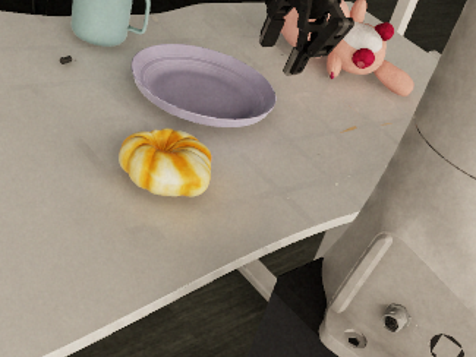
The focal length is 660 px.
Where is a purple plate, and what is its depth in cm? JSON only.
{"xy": [182, 72], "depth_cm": 91.7}
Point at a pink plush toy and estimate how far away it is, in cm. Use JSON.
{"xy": [368, 57], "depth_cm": 103.1}
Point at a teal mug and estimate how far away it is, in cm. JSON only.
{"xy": [107, 16], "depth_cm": 87.7}
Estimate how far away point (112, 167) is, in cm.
71.4
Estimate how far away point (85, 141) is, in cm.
73.5
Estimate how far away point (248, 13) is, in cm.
116.8
